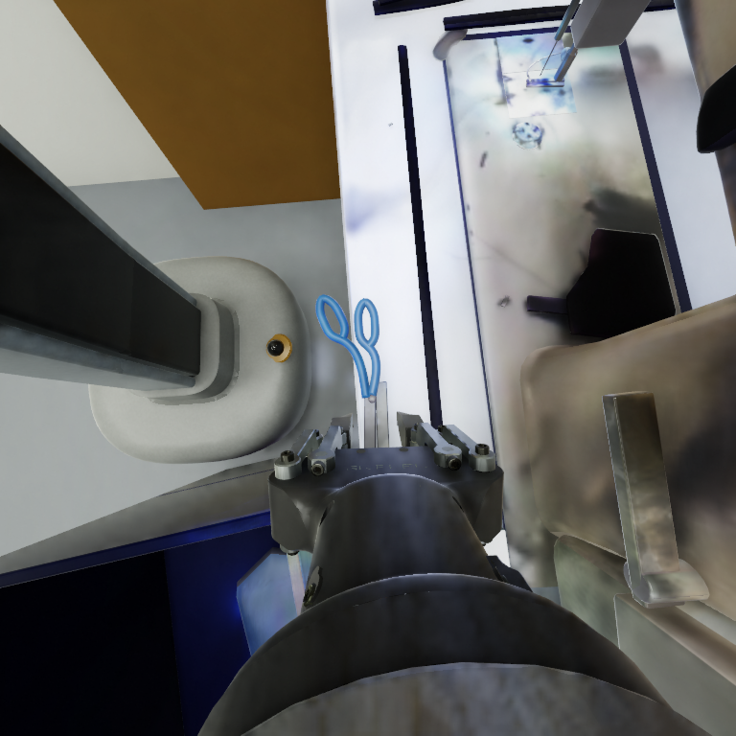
(1) Depth reading at the black flat polygon at (x=618, y=277) (millimetres)?
Solution: 257 millimeters from the camera.
(2) What's the depth of the point at (x=669, y=632) in this frame (millimetres)?
Solution: Depth: 121 millimeters.
(3) Give me the direct distance from the point at (x=288, y=584) to the point at (x=487, y=166). Answer in millimetres.
Solution: Straight line: 654 millimeters.
